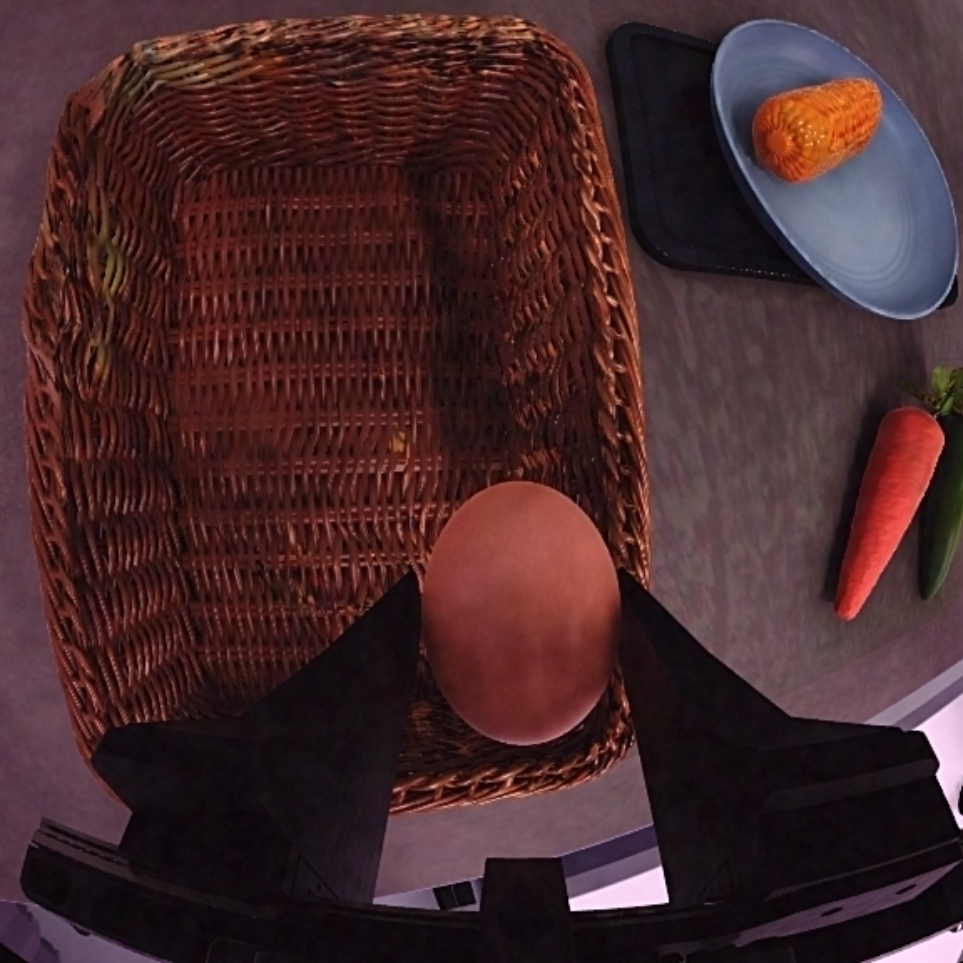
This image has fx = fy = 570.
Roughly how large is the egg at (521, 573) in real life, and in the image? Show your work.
Actual size ~ 5.6 cm
Edges: (521, 481), (521, 745)
Apparent size = 745 - 481 = 264 px
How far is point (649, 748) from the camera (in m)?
0.104
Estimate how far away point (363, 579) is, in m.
0.210
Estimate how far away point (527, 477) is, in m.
0.220
